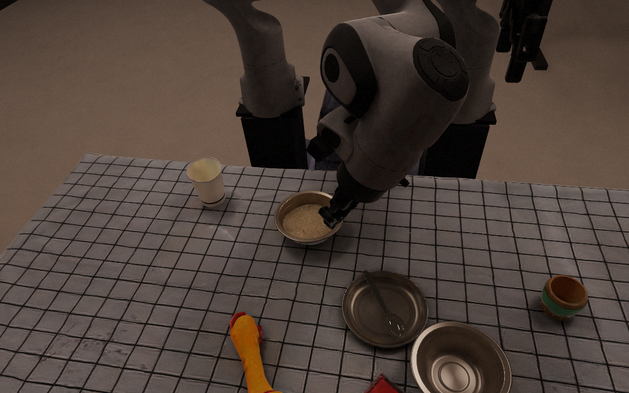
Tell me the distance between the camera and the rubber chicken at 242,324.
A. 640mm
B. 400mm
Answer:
A
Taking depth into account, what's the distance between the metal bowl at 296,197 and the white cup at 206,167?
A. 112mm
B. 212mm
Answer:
B
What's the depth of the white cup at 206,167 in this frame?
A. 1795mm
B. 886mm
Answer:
B
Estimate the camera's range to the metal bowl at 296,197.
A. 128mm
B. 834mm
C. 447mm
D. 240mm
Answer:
B
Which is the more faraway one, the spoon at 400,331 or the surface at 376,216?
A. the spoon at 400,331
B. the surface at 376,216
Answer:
B
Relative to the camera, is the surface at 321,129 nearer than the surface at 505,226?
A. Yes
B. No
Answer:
A
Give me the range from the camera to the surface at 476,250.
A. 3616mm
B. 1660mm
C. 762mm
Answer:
C
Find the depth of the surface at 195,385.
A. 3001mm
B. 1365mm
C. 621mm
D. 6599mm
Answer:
C
